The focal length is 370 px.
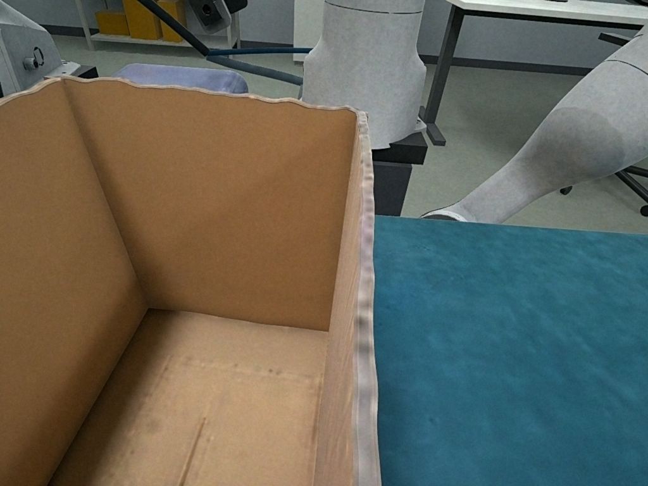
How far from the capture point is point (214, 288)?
0.759 ft

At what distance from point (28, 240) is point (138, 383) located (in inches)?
4.04

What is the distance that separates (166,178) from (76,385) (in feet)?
0.371

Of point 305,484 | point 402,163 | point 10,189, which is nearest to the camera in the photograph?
point 10,189

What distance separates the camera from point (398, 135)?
1.501ft

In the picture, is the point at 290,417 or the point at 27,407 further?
the point at 290,417

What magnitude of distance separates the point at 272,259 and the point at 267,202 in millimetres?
38

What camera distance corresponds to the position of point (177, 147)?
174 mm

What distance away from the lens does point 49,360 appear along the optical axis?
16.5 centimetres

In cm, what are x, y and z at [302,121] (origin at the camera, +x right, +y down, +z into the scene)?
(-0.9, -5.3, 16.0)

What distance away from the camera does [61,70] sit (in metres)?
0.555

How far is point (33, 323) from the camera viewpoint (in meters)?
0.155

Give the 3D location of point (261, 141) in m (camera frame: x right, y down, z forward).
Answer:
(-0.028, -0.046, 0.168)

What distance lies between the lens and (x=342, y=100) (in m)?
0.426

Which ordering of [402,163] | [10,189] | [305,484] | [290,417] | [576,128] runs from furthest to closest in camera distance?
[402,163] > [576,128] > [290,417] > [305,484] > [10,189]

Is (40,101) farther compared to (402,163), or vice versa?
(402,163)

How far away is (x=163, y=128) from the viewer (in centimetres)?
16.9

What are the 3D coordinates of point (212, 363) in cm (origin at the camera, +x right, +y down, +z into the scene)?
(-6.8, 7.3, 22.4)

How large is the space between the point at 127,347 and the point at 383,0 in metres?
0.376

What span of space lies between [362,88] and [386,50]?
0.045m

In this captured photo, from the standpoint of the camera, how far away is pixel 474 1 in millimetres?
1786

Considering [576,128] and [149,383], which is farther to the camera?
[576,128]

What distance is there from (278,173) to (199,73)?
0.499 m
